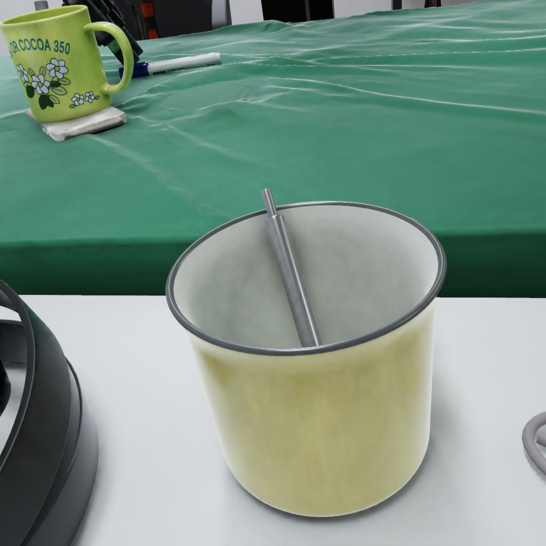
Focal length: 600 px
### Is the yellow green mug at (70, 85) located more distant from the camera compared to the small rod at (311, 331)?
yes

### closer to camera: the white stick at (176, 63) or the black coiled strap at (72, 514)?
the black coiled strap

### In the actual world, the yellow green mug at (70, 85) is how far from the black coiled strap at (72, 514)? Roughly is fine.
47cm

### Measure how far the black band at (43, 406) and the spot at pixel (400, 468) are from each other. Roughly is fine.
13cm

